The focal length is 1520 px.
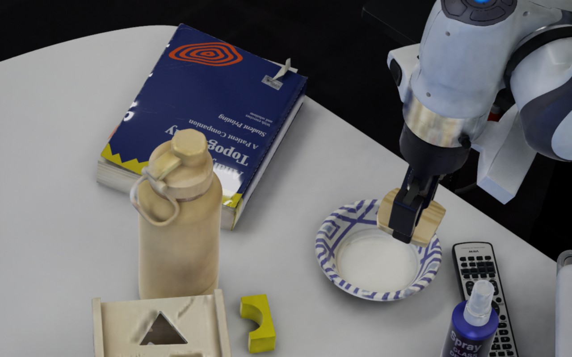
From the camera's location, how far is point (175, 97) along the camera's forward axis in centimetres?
192.0

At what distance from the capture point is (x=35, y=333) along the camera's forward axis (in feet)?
5.721

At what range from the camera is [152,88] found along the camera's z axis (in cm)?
192.4

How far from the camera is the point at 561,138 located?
143.7cm

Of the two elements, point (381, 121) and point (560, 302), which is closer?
point (560, 302)

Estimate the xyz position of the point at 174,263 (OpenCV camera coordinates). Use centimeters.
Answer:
(-12.2, 9.4, 167.8)

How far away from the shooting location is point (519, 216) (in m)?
2.879

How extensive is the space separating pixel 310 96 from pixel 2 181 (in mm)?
1238

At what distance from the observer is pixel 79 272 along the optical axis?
5.916 feet

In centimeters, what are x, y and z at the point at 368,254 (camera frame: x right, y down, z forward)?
(10.0, 9.2, 184.5)

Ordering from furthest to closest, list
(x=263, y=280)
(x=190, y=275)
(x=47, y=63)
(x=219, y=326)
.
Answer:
(x=47, y=63) > (x=263, y=280) > (x=190, y=275) > (x=219, y=326)

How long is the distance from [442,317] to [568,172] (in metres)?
0.301

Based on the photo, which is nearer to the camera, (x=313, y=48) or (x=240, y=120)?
(x=240, y=120)

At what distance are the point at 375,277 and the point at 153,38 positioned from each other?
0.485m

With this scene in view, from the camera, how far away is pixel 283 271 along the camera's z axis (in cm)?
182.4

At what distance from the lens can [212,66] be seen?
1.954m

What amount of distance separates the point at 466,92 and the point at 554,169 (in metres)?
0.529
